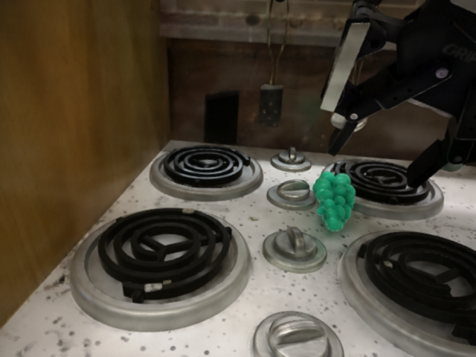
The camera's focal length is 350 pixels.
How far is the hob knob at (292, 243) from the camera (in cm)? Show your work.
Real span ≈ 3.3 cm
Endpoints: (279, 233), (310, 256)
Apparent span = sqrt((310 - 279)^2 + (256 - 233)^2) = 39 px
Depth = focal length * real span / apparent span = 350 * 3.3 / 39 = 29.6 cm
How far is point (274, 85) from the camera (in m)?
0.418
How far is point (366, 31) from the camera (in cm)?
18.8
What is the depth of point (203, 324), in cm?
22.3
